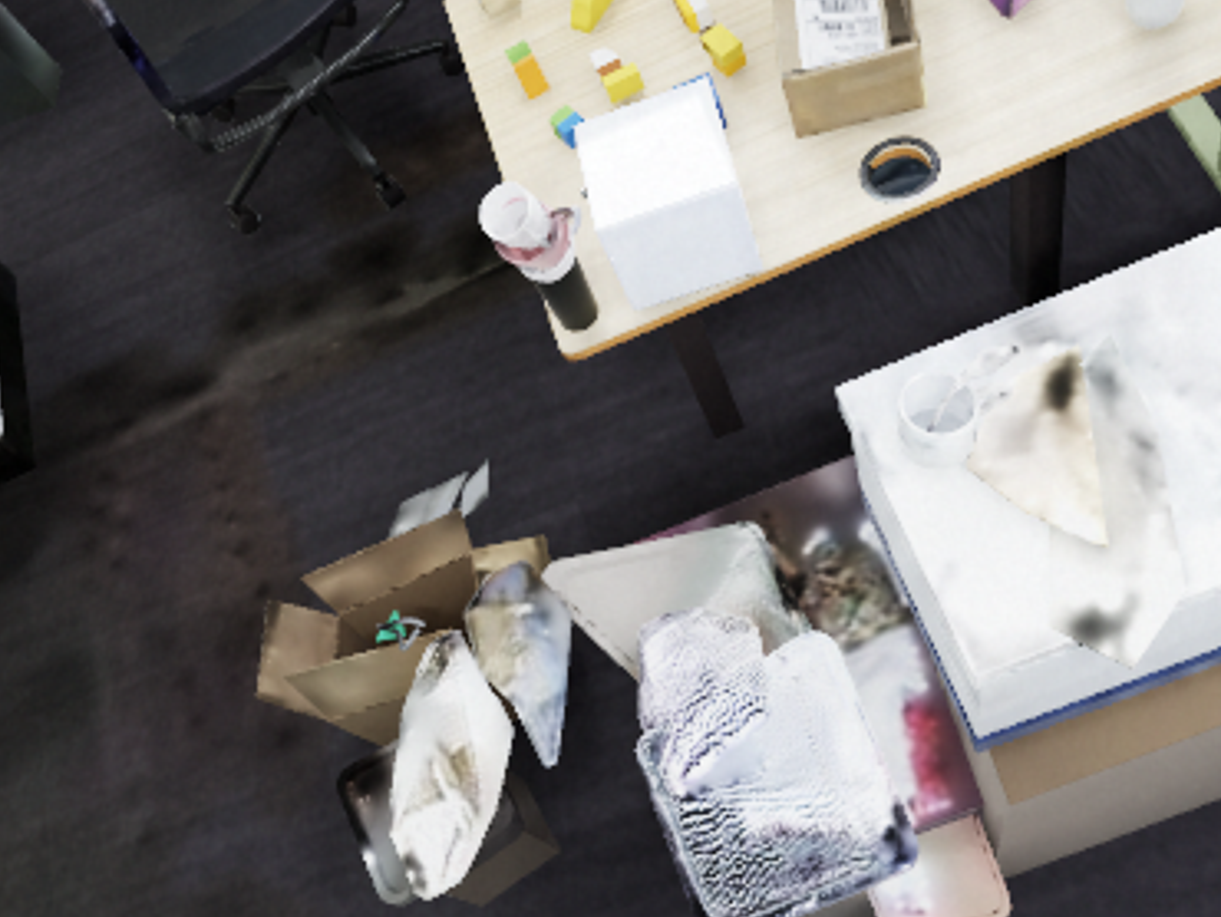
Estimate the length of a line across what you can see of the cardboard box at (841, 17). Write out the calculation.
True size ≈ 16.6 cm
Opposite edges: (775, 28), (914, 5)
Apparent size = √((914 - 775)² + (28 - 5)²) = 141 px
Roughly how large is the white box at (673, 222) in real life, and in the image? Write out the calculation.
True size ≈ 22.6 cm
Opposite edges: (633, 103), (696, 291)
Apparent size = √((696 - 633)² + (291 - 103)²) = 198 px
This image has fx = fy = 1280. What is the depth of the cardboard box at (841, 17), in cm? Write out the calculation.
Distance from the camera = focal length × true size / apparent size = 1280 × 16.6 / 141 = 150.7 cm
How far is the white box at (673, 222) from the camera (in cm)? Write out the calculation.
Distance from the camera = focal length × true size / apparent size = 1280 × 22.6 / 198 = 146.1 cm
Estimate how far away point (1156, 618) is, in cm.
112.1
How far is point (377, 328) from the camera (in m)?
2.798
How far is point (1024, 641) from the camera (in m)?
1.150
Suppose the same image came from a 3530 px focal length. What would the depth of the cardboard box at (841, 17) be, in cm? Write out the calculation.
Distance from the camera = focal length × true size / apparent size = 3530 × 16.6 / 141 = 415.6 cm
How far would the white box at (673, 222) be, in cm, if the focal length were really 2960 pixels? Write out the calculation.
Distance from the camera = focal length × true size / apparent size = 2960 × 22.6 / 198 = 337.9 cm
